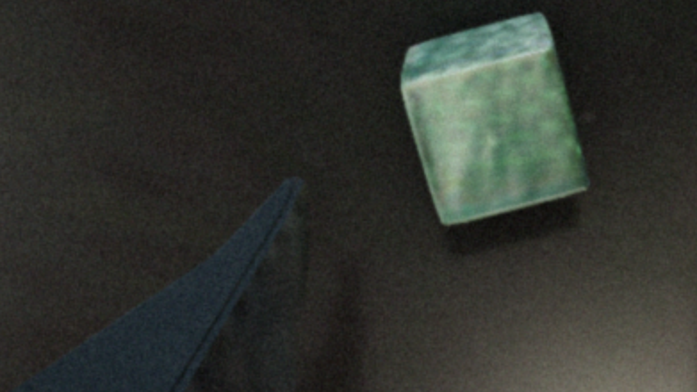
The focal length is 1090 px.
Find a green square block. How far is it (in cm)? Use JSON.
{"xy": [478, 118], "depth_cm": 20.0}
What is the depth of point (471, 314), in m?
0.244
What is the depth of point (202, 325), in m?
0.126
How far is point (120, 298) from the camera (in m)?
0.240
